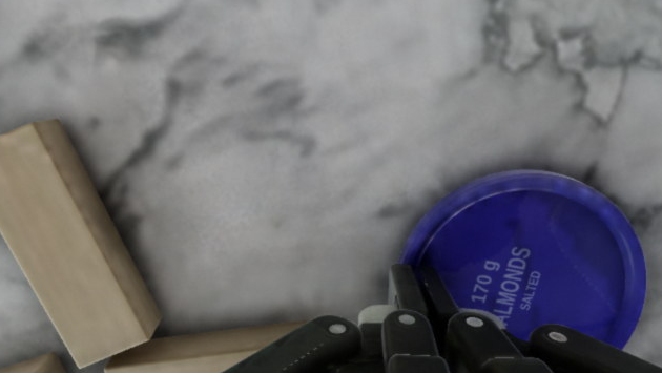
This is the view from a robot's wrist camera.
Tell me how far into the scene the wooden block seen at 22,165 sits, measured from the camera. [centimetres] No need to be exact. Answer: ~14 cm
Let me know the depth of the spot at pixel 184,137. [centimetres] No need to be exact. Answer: ~15 cm
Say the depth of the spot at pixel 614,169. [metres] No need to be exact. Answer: ~0.17 m
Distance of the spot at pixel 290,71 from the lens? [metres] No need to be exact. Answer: ~0.15 m
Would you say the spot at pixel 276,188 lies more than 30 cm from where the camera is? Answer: no
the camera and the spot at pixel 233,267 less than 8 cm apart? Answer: no
